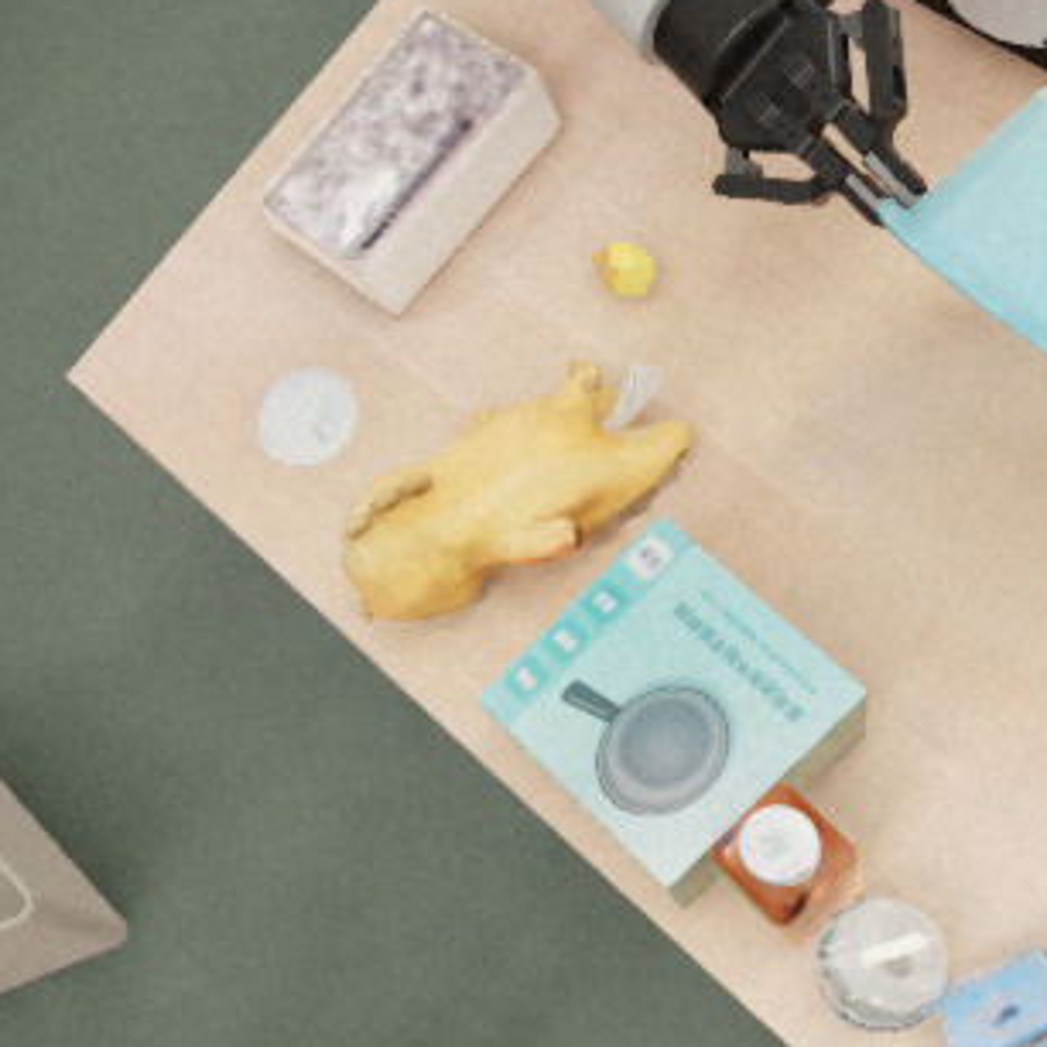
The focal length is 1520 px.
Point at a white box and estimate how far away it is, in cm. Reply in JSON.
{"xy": [490, 169], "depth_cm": 103.7}
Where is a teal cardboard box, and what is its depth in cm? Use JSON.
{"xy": [634, 692], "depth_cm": 83.8}
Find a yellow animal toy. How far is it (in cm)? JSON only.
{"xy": [460, 535], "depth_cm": 89.8}
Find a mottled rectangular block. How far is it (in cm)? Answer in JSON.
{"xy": [333, 210], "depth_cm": 104.3}
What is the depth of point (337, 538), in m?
1.025
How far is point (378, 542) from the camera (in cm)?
90.8
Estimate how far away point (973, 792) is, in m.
0.860
